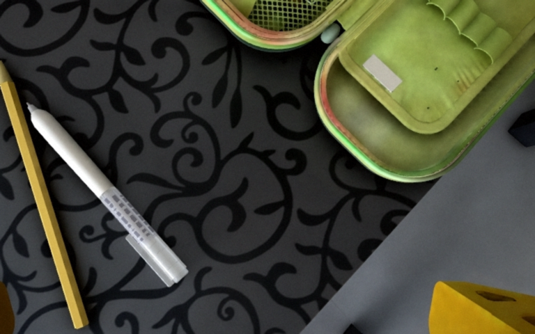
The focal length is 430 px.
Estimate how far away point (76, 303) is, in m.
0.240
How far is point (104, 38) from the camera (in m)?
0.268
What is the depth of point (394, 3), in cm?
26.1
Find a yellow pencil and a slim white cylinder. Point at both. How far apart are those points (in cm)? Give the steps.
Yellow pencil: pixel (26, 137), depth ≈ 25.1 cm
Slim white cylinder: pixel (104, 188), depth ≈ 24.6 cm
Offset across the image ≈ 5.7 cm
Depth offset = 25.1 − 24.6 = 0.5 cm
Distance = √(offset across the image² + depth offset²) = √(5.7² + 0.5²) = 5.7 cm
